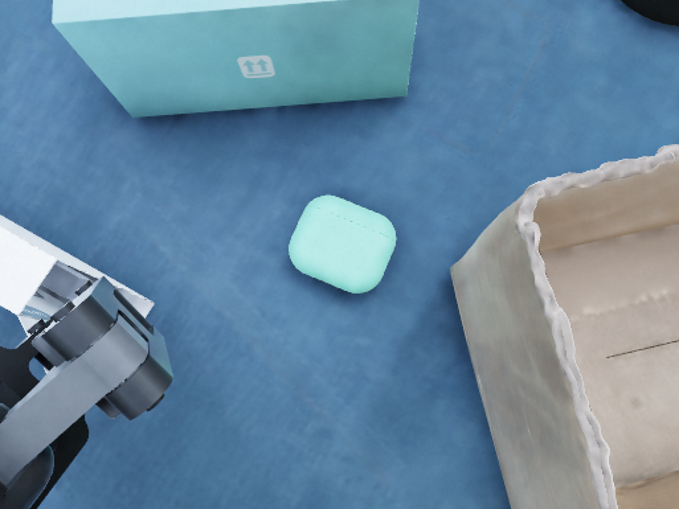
<question>The surface at (498, 276) and the surface at (632, 452): which is further from the camera?</question>
<answer>The surface at (632, 452).</answer>
<question>What is the depth value of the surface at (66, 358)? Round it.</question>
<answer>0.11 metres.</answer>
<question>What depth does the camera see the surface at (610, 263) at? Round it.</question>
<answer>0.32 metres.</answer>
<question>How far from the camera would you say the surface at (130, 352) is? Round it.</question>
<answer>0.12 metres.</answer>
<question>Tell me the distance from the viewpoint to the surface at (275, 90). Round it.</question>
<answer>0.33 metres.</answer>
<question>How far away does the surface at (32, 438) sit from the point where this was shot? Round it.</question>
<answer>0.11 metres.</answer>
